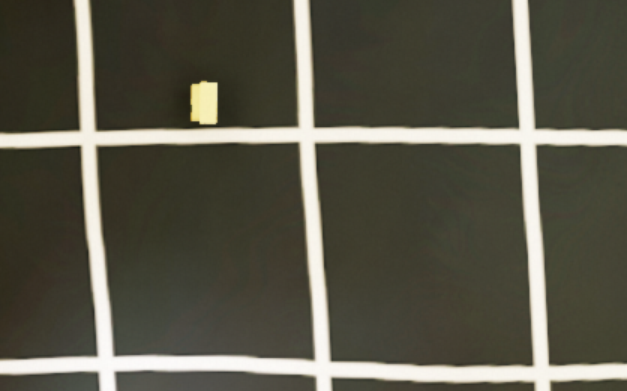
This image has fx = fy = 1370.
Can you tell how far the loose yellow brick at pixel column 203, row 104 is from the camera in millimetres? Digits only.
Answer:
259
How far does the camera sit from the spot at pixel column 497, row 30 in millimetres? Digits only.
Answer:
266
distance the spot at pixel column 414, row 214 and the loose yellow brick at pixel column 203, row 104
I need it in millimetres. Digits only.
Answer:
46
How far is the spot at pixel column 486, row 382 from where the picture was taken in millimetres? Digits only.
Answer:
267
Please report the distance between the lens and the spot at pixel column 437, row 120. I need it in millimetres. Digits only.
Answer:
266
